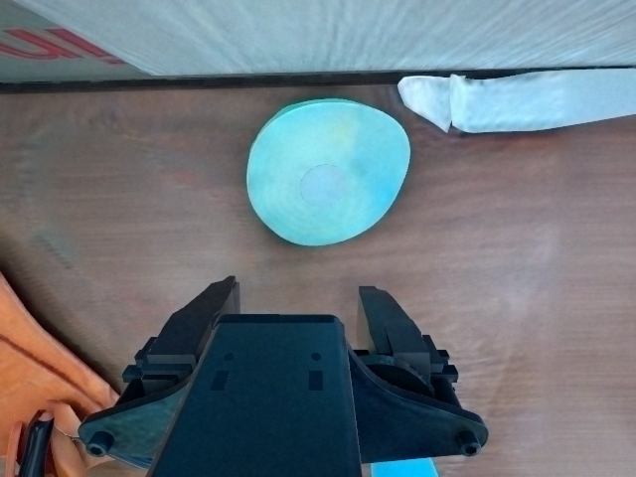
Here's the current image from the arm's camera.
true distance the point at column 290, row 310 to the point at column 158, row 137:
4.2 inches
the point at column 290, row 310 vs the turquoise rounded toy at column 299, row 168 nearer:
the turquoise rounded toy at column 299, row 168
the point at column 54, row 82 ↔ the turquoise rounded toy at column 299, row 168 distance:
4.9 inches
